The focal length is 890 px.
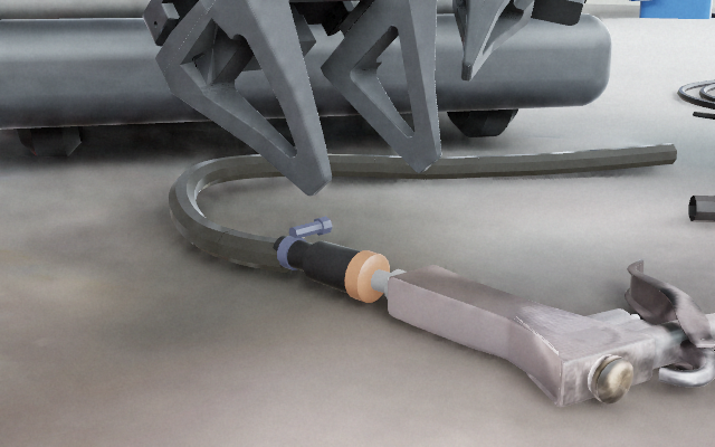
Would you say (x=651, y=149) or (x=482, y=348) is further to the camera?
(x=651, y=149)

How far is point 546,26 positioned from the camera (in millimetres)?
637

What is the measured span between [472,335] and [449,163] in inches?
10.88

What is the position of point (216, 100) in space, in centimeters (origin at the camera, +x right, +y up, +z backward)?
(-5.5, 4.8, -34.6)

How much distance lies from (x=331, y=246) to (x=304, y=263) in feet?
0.05

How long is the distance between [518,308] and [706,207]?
0.22 metres

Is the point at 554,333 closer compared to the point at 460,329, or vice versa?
the point at 554,333

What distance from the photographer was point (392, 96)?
61.8 cm

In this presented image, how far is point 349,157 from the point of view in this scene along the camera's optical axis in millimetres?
577

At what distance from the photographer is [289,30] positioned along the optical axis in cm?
32.2

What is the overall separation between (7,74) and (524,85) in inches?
13.73

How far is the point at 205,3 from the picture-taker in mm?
327

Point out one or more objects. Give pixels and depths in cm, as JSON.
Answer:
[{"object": "air blow gun", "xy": [617, 338], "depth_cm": 29.4}, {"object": "coiled black cable", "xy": [707, 97], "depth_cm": 94.3}, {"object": "black air hose", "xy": [496, 168], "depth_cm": 58.8}]

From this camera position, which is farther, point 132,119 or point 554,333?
point 132,119

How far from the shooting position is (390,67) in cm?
61.0

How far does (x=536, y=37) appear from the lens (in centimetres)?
63.2

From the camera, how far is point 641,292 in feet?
1.17

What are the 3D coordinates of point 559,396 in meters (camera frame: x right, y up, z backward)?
(0.064, -0.055, -0.282)
